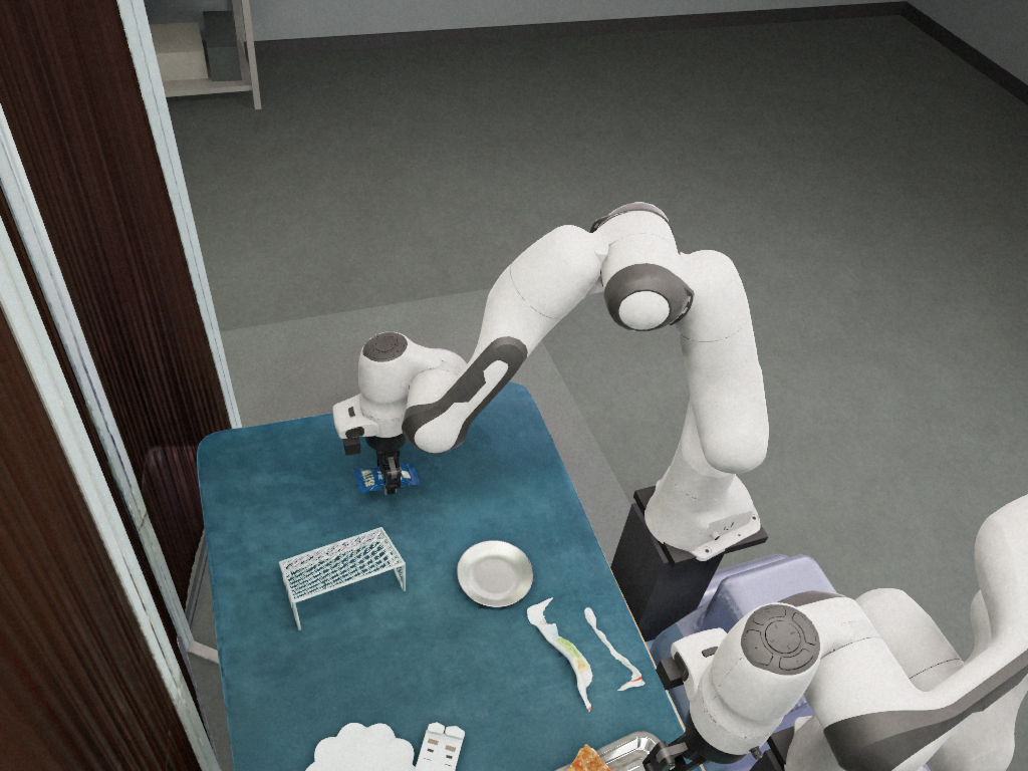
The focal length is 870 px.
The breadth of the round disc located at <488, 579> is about 0.4 ft.
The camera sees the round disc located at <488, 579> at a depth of 5.1 ft.
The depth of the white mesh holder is 4.8 ft.
